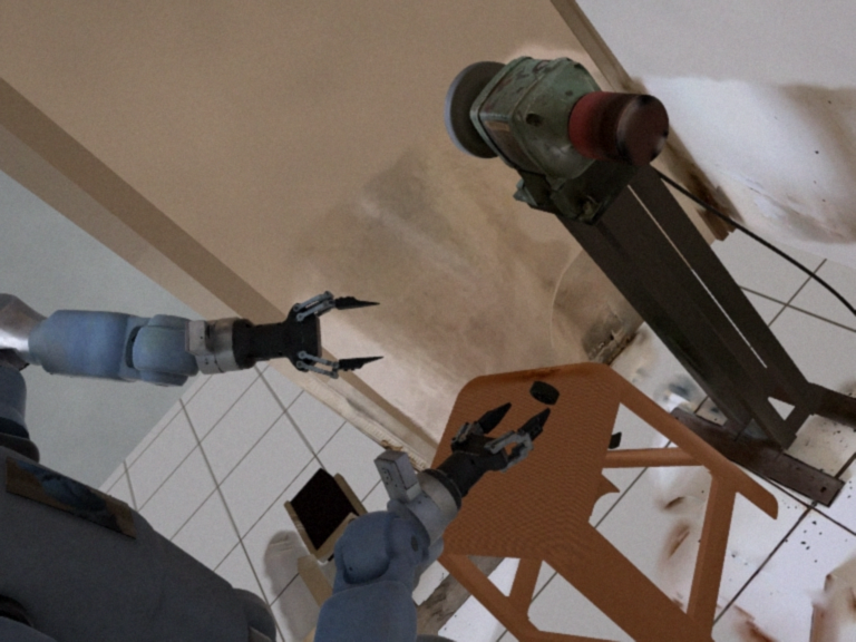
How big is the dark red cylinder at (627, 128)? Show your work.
True size ≈ 11.6 cm
Endpoints: (568, 124), (668, 132)
Size in the image = sqrt((668 - 568)^2 + (132 - 124)^2) = 100 px
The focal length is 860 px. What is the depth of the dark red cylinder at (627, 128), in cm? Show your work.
Depth = focal length * true size / size in the image = 860 * 11.6 / 100 = 99.8 cm
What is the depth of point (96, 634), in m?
0.85
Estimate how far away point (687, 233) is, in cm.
124.2
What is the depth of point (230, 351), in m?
1.16
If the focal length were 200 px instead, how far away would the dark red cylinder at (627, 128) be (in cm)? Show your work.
Depth = focal length * true size / size in the image = 200 * 11.6 / 100 = 23.2 cm
